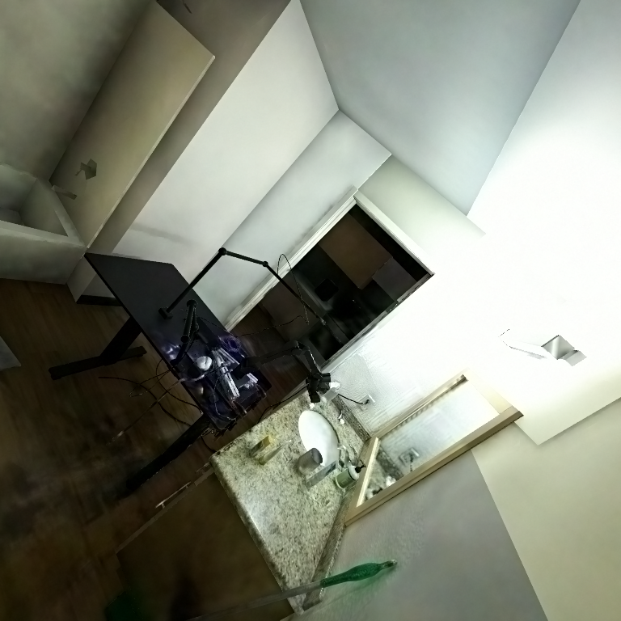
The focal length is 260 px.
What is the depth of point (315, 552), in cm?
100.3
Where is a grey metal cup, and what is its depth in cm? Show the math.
Position in the image: (315, 457)
Edge pixels: (298, 469), (320, 453)
Span in the image = √((320 − 298)² + (469 − 453)²) = 27 px
Real span ≈ 13.0 cm
Depth = focal length × real span / span in the image = 260 × 13.0 / 27 = 125.2 cm
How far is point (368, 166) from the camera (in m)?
1.990
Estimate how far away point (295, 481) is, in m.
1.180
